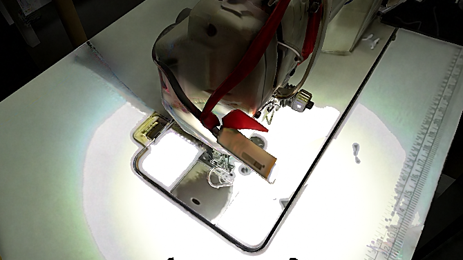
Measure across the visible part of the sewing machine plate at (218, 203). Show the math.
True span: about 6.3 cm
Edges: (184, 176), (228, 207)
Span in the image = sqrt((228 - 184)^2 + (207 - 176)^2) = 54 px
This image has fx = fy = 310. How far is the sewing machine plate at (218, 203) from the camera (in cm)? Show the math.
Depth = focal length * true span / span in the image = 310 * 6.3 / 54 = 36.2 cm
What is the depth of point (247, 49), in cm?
18.5
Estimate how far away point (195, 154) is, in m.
0.381
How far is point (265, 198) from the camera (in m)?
0.345
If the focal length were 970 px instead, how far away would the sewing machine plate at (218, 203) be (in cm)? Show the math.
Depth = focal length * true span / span in the image = 970 * 6.3 / 54 = 113.2 cm
